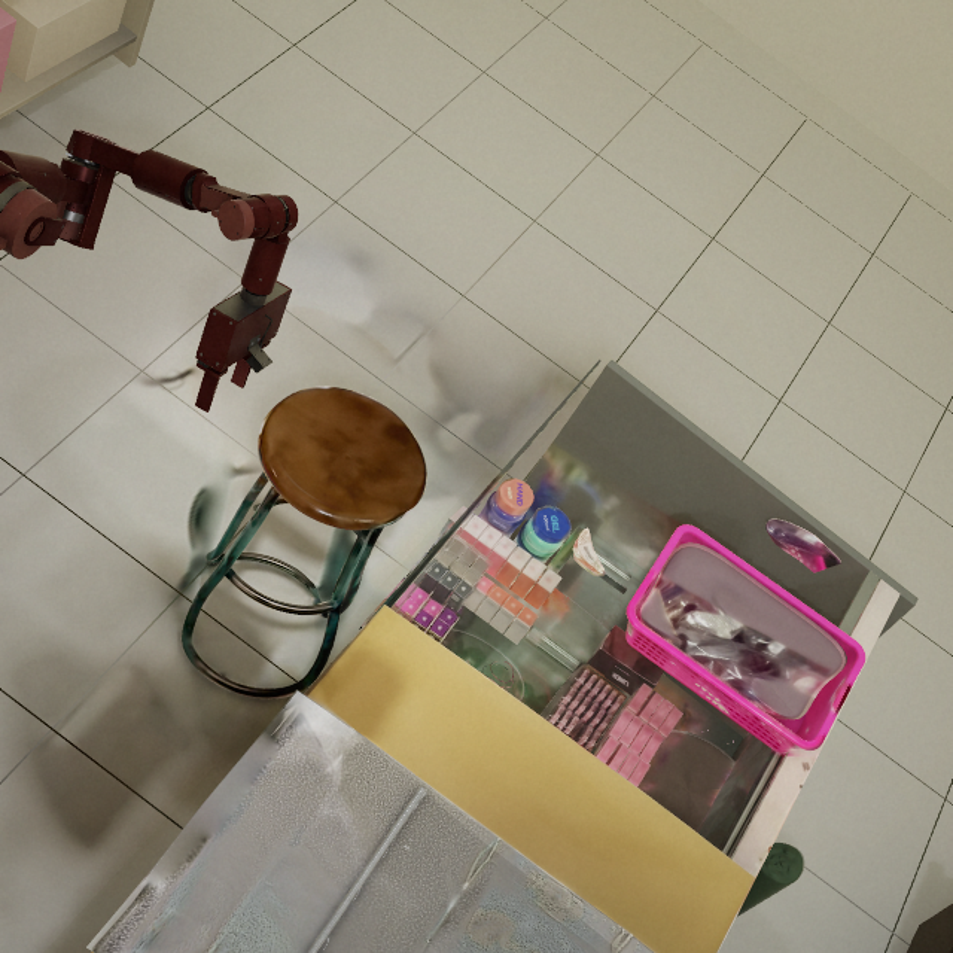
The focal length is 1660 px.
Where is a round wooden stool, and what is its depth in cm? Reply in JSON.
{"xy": [320, 466], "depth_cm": 271.4}
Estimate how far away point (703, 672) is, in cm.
233.5
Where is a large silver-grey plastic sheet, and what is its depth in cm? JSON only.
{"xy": [274, 855], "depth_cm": 201.5}
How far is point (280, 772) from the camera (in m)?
2.085
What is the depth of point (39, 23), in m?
3.579
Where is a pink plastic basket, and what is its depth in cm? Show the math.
Pixel: (813, 719)
Endpoints: (646, 575), (838, 711)
Span in the image = √((838 - 646)² + (711 - 575)²) = 235 px
Physical span ≈ 33.8 cm
Distance from the camera = focal length · physical span / span in the image = 1660 · 33.8 / 235 = 238.8 cm
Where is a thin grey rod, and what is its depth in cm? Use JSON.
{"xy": [313, 947], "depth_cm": 195.7}
